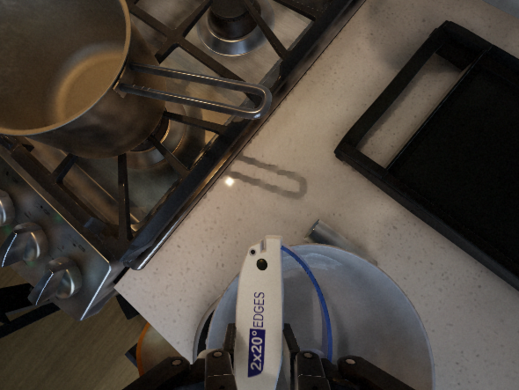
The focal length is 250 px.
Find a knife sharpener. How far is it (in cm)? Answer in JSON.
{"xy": [266, 356], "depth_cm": 14.9}
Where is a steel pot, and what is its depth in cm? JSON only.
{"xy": [54, 37], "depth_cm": 29.2}
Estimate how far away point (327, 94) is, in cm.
34.4
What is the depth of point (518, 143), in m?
0.294
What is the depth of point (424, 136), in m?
0.308
